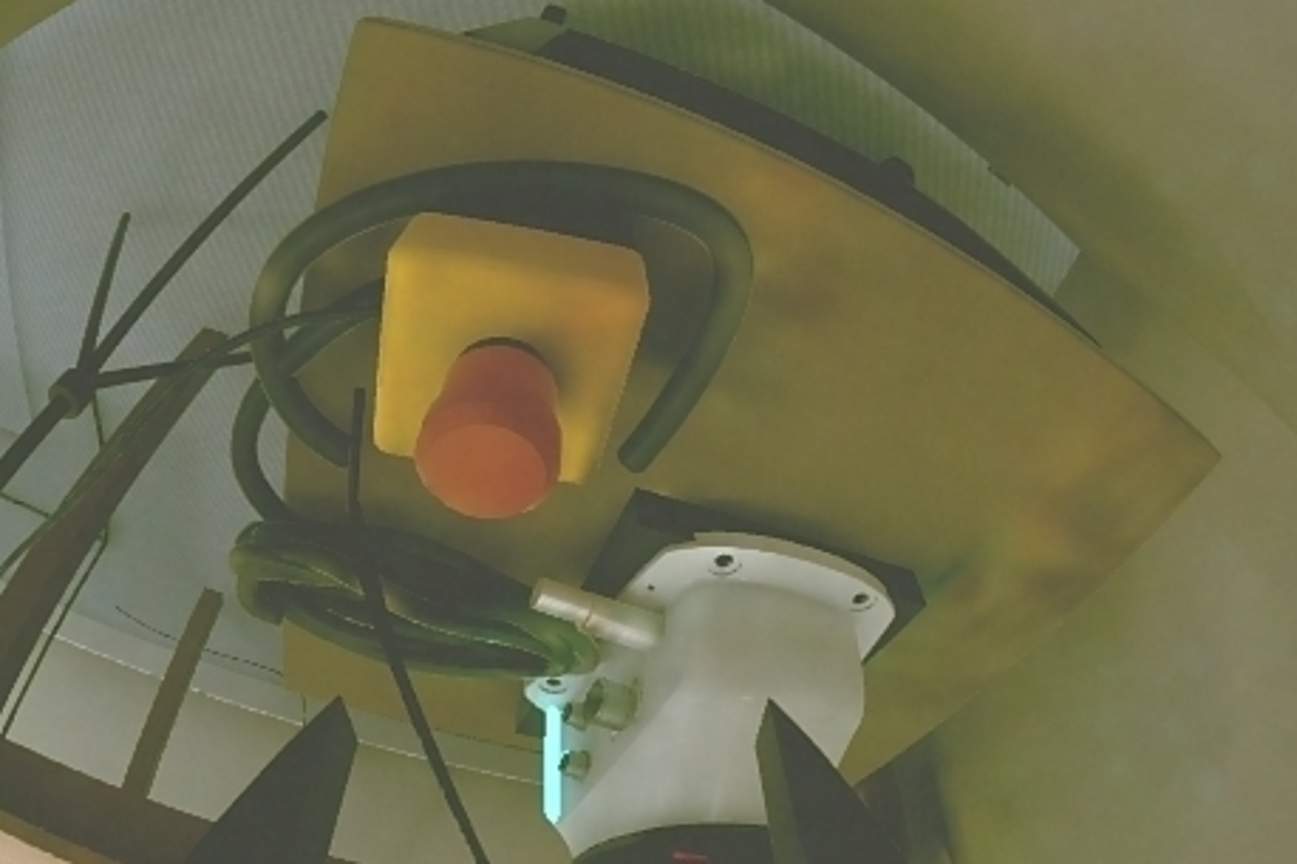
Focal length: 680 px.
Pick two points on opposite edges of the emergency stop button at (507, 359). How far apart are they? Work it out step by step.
Actual size ≈ 7.3 cm
Opposite edges: (379, 346), (628, 372)
Size in pixels = √((628 - 379)² + (372 - 346)²) = 250 px
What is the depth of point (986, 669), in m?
0.421
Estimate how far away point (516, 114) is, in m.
0.197
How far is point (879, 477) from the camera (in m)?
0.302
